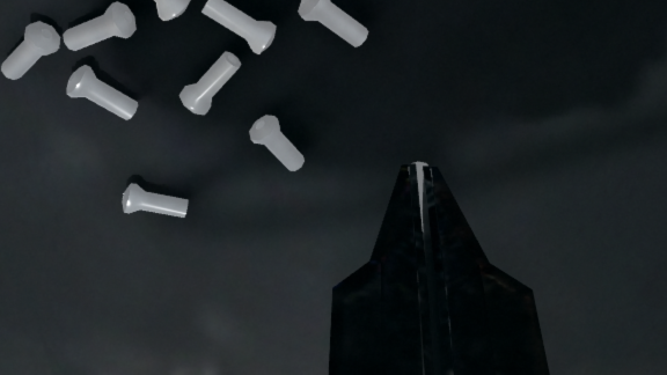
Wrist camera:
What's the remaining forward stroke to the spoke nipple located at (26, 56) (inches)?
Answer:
0.3
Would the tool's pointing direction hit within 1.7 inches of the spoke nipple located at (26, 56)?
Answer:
No.
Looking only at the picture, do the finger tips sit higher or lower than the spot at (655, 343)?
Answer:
Higher.
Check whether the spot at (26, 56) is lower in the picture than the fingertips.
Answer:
No.
